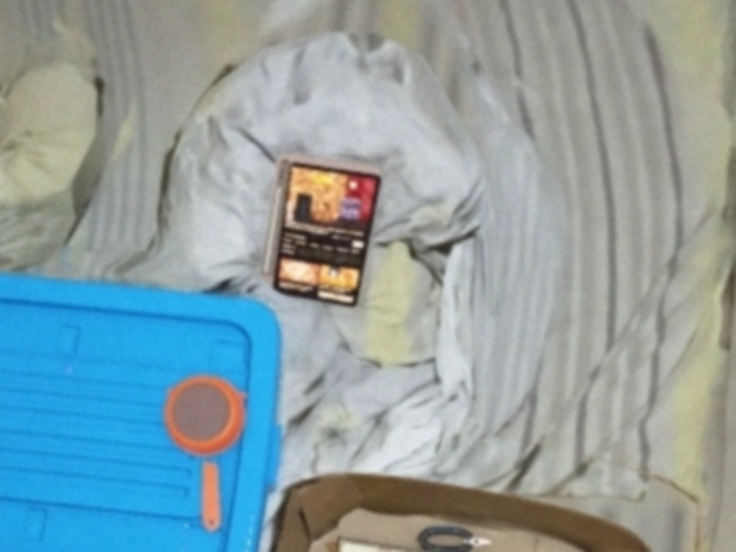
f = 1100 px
Input: Find the real distance, not the image one, between the cream pillow at (28, 223) and point (490, 184). Round it. Say it as you would aloud.
Output: eighty-one centimetres
Input: Find the real distance, not the image one, between point (264, 246) and the orange strainer at (205, 404). Round it. Say it as you would aloud.
Output: thirty-three centimetres
Input: Find the real distance, not the image one, between point (194, 116) and point (321, 521). Round it. Say it as you would aloud.
Output: seventy-seven centimetres
Input: Find the real distance, not the image one, between point (336, 182) and point (385, 504). Round it. Say it as you would aloud.
Output: fifty-six centimetres
Input: depth from camera for point (490, 184)
Round it. Say it as you would aloud.
Output: one hundred ninety-nine centimetres
Input: camera to the cream pillow at (28, 223) distance pls
Round it. Say it as you would aloud.
Output: one hundred eighty-five centimetres
Input: Does the orange strainer at (205, 404) sit beyond the 80 centimetres mark from the camera?
Output: yep
Input: Need depth of point (336, 182) from the camera. Round it. Say it as you would aloud.
Output: one hundred eighty-eight centimetres
